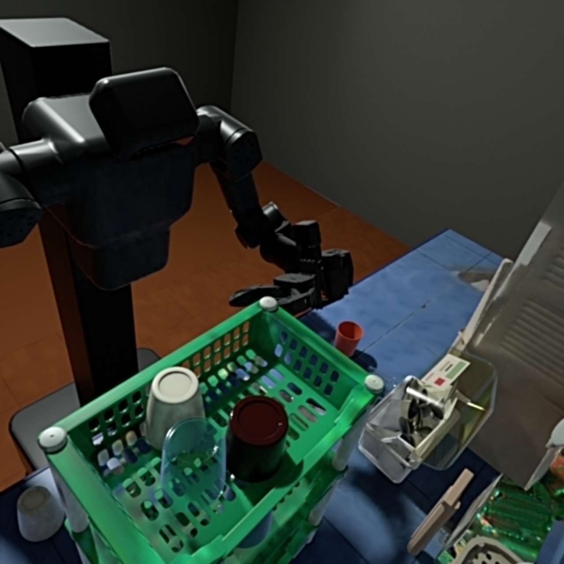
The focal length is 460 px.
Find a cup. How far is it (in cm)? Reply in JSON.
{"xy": [45, 516], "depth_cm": 79.3}
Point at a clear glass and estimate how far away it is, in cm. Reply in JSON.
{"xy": [194, 475], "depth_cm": 44.8}
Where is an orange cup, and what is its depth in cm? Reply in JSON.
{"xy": [354, 334], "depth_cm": 126.5}
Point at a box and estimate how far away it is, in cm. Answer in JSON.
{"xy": [450, 386], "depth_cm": 86.5}
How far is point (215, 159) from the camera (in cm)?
94.9
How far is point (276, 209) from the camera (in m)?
1.198
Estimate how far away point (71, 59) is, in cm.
82.9
